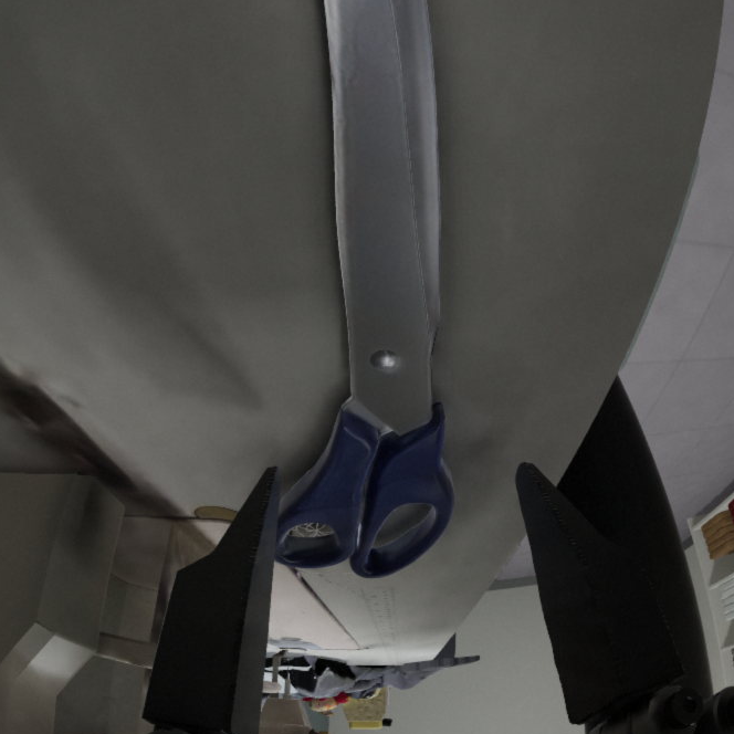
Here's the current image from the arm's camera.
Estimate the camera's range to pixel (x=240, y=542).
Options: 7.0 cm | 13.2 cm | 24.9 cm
7.0 cm
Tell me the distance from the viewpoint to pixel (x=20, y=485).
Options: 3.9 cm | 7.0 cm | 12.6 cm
12.6 cm
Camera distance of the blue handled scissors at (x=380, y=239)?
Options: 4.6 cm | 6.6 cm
6.6 cm
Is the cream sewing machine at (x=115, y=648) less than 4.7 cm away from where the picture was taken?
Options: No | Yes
No
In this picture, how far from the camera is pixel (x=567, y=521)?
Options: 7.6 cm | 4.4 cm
7.6 cm
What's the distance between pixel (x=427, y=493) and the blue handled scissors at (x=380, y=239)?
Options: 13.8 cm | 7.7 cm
7.7 cm
